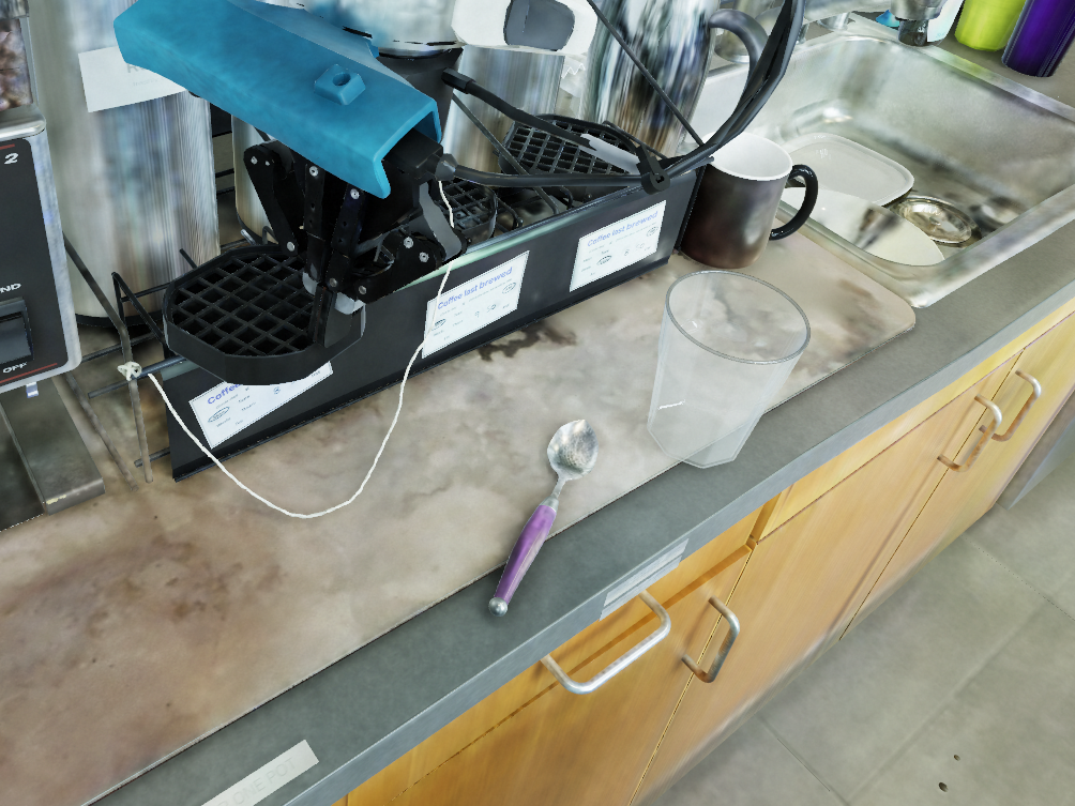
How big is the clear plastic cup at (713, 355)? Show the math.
True size ~ 13.6 cm
Opposite edges: (658, 445), (761, 279)
Size in the image = sqrt((761 - 658)**2 + (445 - 279)**2) = 195 px
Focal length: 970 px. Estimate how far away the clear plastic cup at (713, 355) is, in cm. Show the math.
Distance = focal length * true size / size in the image = 970 * 13.6 / 195 = 67.7 cm
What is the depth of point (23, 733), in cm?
49.5
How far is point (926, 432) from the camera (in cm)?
100.3
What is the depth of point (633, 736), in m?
0.958
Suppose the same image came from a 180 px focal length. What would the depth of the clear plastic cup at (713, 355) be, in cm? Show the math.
Distance = focal length * true size / size in the image = 180 * 13.6 / 195 = 12.6 cm
